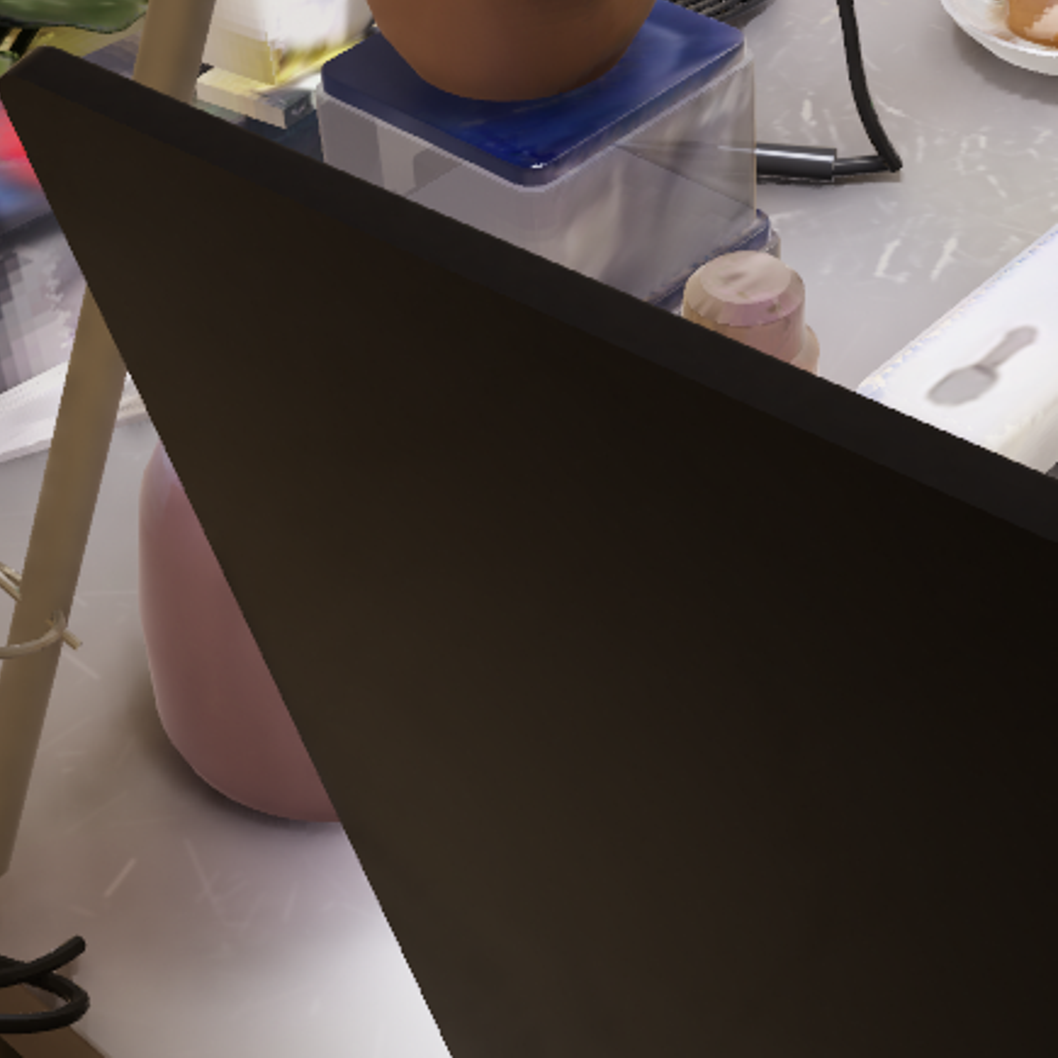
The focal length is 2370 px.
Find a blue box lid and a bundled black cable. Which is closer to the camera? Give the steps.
Blue box lid: at (597, 115), depth ≈ 52.2 cm
Bundled black cable: at (723, 1), depth ≈ 75.1 cm
Comparison: 52.2 < 75.1
Closer: blue box lid
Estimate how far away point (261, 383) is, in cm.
26.5
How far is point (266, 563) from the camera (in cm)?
30.5
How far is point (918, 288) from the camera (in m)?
0.641
